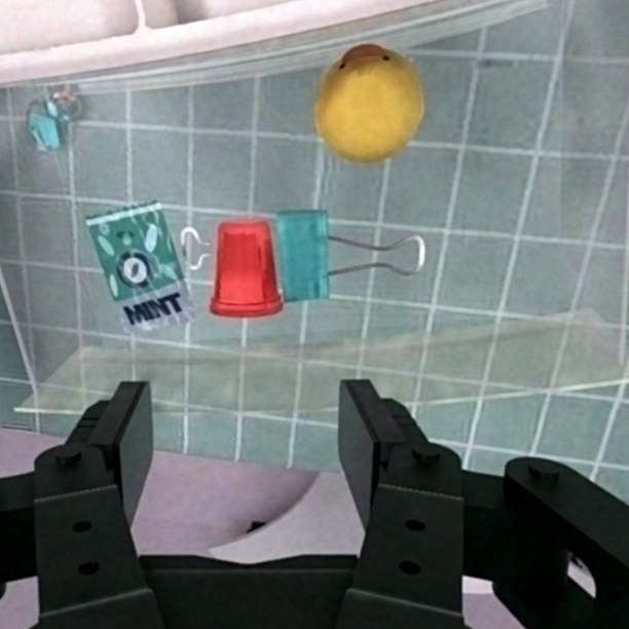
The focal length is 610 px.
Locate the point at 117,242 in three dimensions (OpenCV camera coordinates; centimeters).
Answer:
(-8.0, -2.9, 23.8)

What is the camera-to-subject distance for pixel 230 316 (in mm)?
223

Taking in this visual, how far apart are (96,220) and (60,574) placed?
19.0cm

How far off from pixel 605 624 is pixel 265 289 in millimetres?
155

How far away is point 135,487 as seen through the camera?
0.129 meters

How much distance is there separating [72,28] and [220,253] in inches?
3.57

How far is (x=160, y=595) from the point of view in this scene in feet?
0.248

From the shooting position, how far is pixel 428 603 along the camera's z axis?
0.070m

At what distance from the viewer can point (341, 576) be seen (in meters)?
0.082

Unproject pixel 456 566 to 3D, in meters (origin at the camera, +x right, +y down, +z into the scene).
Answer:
(0.017, 0.030, 0.076)

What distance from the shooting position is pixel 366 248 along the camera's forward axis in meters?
0.234

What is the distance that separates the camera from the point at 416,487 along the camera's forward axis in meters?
0.103

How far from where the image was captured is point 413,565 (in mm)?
77
